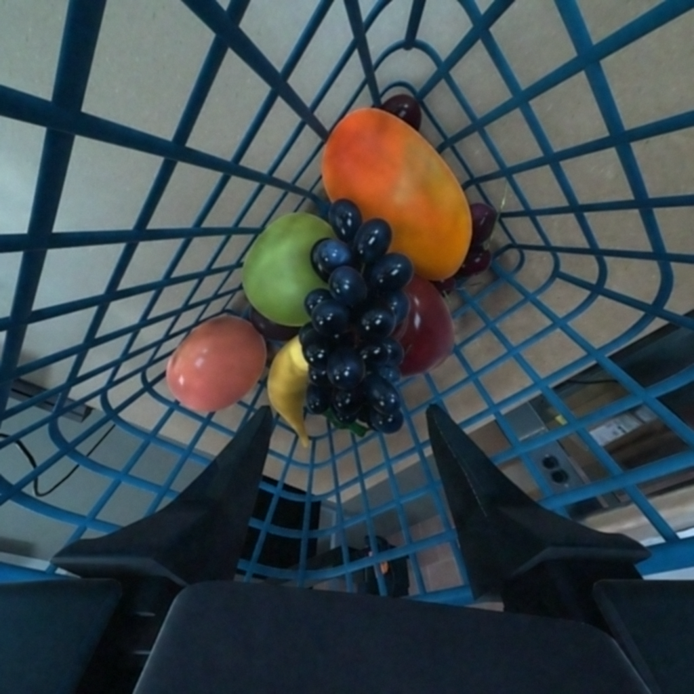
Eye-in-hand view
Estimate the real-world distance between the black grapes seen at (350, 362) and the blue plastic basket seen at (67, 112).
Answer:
9 cm.
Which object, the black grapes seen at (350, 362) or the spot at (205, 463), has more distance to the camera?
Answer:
The spot at (205, 463).
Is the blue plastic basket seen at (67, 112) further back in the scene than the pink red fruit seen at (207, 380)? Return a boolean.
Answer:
False
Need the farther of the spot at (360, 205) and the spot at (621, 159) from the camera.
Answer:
The spot at (360, 205).
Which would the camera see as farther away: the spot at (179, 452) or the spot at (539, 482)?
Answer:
The spot at (179, 452).
